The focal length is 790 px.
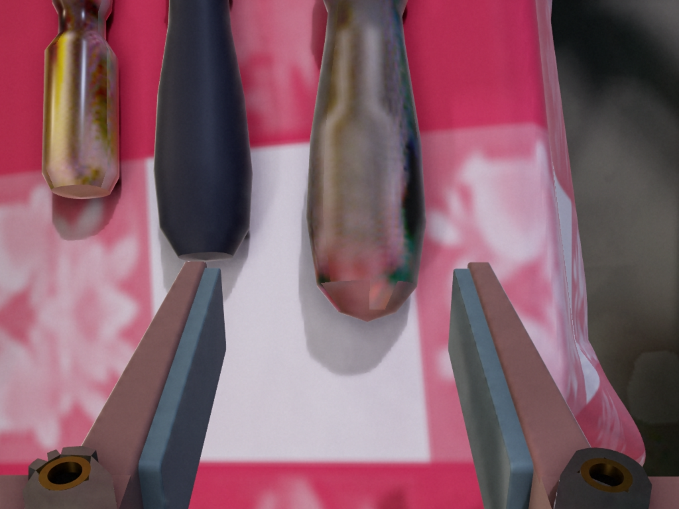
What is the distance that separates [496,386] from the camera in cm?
12.1

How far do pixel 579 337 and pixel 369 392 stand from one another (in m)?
0.18

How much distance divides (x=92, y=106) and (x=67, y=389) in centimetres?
9.5

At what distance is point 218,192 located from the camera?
234mm

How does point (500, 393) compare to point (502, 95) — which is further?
point (502, 95)

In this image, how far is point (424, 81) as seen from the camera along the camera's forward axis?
25.0cm

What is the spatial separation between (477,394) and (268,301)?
13.3 centimetres

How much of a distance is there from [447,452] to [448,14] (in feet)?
0.44

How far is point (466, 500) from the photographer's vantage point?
23.5 cm

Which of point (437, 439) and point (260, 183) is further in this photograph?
point (260, 183)

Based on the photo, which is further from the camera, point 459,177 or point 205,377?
point 459,177

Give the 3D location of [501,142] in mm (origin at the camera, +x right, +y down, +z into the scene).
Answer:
(49, -34, 242)

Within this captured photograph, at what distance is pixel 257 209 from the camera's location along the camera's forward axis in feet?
0.85

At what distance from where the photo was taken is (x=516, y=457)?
106mm

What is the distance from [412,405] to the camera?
24.1 cm

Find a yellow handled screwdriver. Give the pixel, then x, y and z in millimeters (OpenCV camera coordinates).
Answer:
[69, 170], at (-85, -26, 251)

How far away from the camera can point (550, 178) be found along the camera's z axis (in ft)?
0.81

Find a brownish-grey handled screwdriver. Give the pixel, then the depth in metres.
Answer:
(353, 160), 0.218 metres

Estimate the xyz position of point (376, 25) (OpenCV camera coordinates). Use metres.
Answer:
(0.011, -0.066, 0.229)
